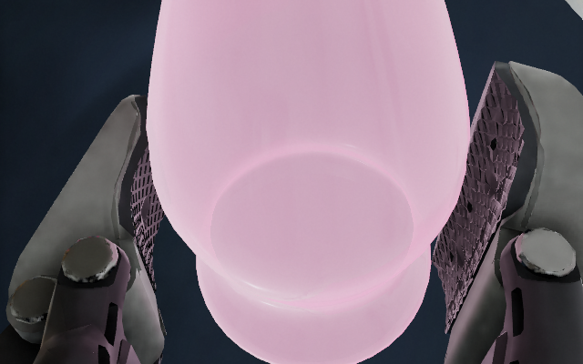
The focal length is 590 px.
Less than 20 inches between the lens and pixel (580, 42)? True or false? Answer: True
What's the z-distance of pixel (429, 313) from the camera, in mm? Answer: About 220 millimetres.
